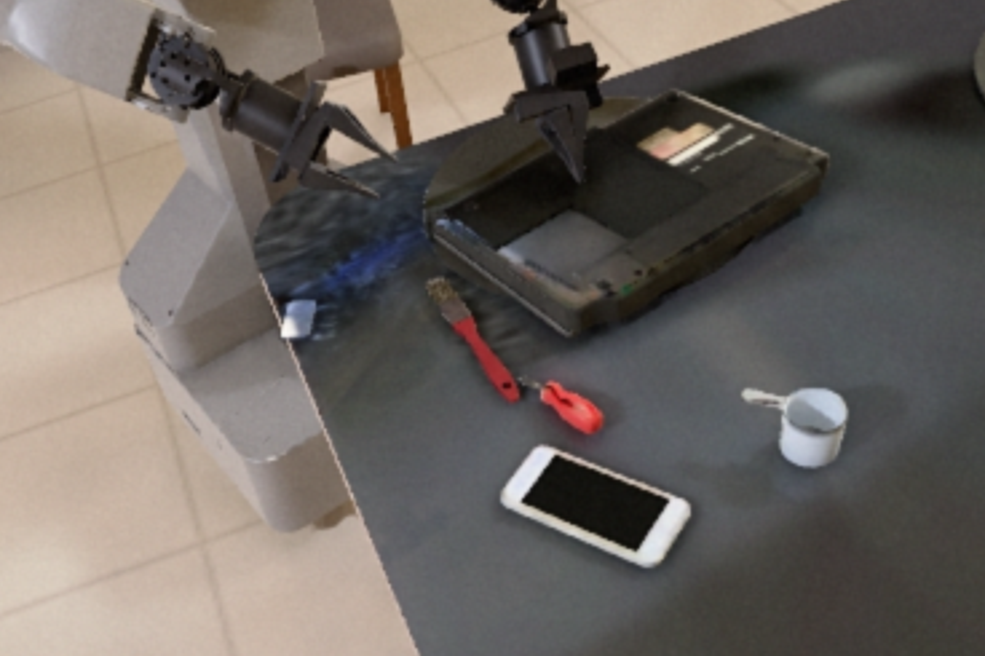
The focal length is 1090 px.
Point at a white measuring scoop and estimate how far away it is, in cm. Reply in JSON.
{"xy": [820, 427], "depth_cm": 93.1}
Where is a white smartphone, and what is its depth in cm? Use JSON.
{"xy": [563, 488], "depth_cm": 92.7}
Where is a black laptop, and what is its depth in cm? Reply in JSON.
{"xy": [576, 253], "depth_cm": 107.8}
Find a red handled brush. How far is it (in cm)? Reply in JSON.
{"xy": [493, 368], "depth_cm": 103.9}
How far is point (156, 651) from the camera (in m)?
1.84
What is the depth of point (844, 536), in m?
0.86
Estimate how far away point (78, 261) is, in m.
2.61
